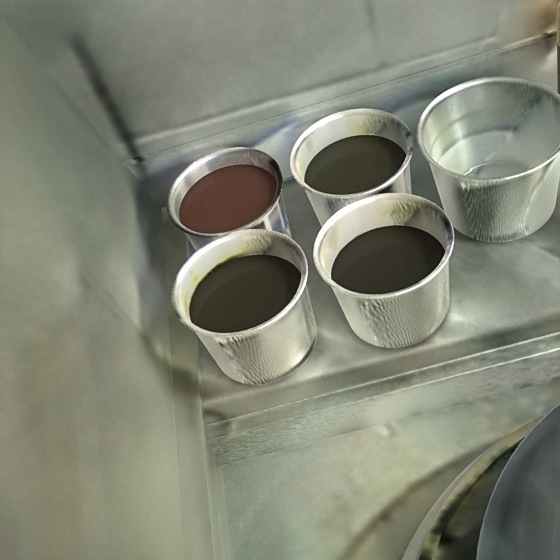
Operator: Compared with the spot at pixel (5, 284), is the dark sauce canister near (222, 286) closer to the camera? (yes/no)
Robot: No
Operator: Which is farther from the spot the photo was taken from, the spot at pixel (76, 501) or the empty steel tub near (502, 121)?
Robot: The empty steel tub near (502, 121) is farther.
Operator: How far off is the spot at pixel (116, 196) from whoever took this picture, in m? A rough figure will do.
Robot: Roughly 1.10 m from the viewpoint.
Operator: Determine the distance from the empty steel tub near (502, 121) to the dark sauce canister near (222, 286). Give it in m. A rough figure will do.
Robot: The distance is about 0.42 m.
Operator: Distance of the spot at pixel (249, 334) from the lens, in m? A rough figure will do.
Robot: 0.93 m, roughly.
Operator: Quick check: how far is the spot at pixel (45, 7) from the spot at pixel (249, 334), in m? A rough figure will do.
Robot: About 0.45 m.
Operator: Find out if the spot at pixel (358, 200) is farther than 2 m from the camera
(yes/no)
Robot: No
